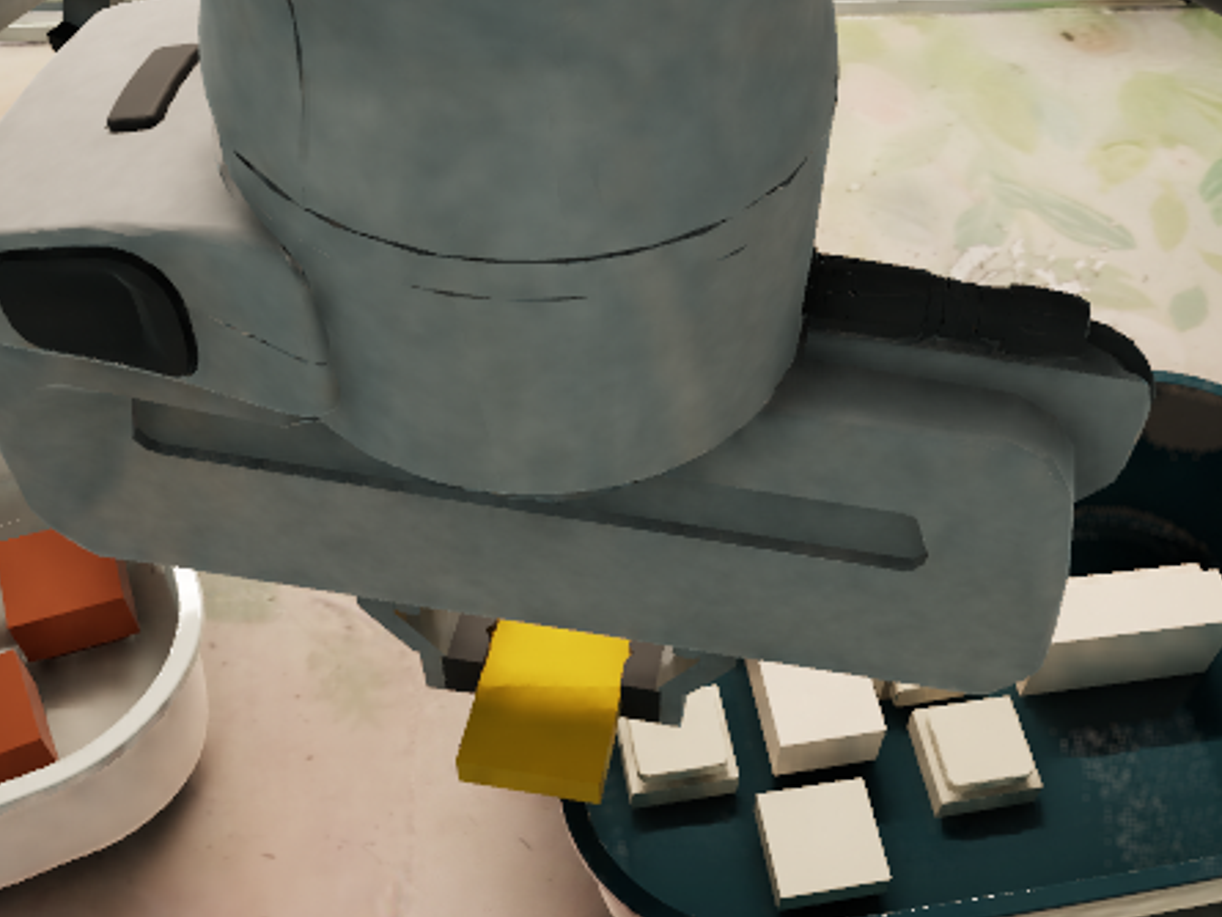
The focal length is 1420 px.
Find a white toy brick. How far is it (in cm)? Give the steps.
Position in the image: (844, 855)
Edges: (812, 785), (832, 900)
Size in pixels = sqrt((832 - 812)^2 + (900 - 785)^2) = 117 px
True size: about 3.3 cm
Depth = focal length * true size / size in pixels = 1420 * 3.3 / 117 = 40.1 cm
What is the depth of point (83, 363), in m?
0.227
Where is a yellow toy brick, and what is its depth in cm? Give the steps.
Position in the image: (553, 704)
Edges: (475, 699), (617, 722)
Size in pixels = sqrt((617 - 475)^2 + (722 - 699)^2) = 144 px
True size: about 3.2 cm
Depth = focal length * true size / size in pixels = 1420 * 3.2 / 144 = 31.6 cm
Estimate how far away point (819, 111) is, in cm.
19.1
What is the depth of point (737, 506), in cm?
25.1
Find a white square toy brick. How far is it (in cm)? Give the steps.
Position in the image: (987, 772)
Edges: (958, 703), (990, 809)
Size in pixels = sqrt((990 - 958)^2 + (809 - 703)^2) = 111 px
True size: about 3.3 cm
Depth = focal length * true size / size in pixels = 1420 * 3.3 / 111 = 42.2 cm
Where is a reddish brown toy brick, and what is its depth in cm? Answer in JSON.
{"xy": [59, 577], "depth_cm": 41.4}
